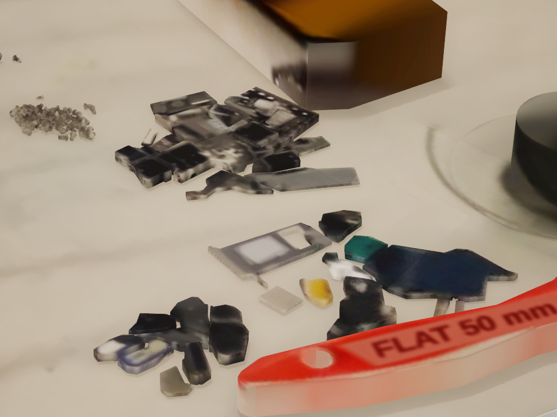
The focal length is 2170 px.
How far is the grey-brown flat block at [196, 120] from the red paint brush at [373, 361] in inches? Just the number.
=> 6.2
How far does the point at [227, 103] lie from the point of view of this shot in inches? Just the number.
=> 30.1
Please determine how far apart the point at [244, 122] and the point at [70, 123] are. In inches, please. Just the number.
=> 2.4
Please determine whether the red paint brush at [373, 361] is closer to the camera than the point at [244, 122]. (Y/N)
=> Y
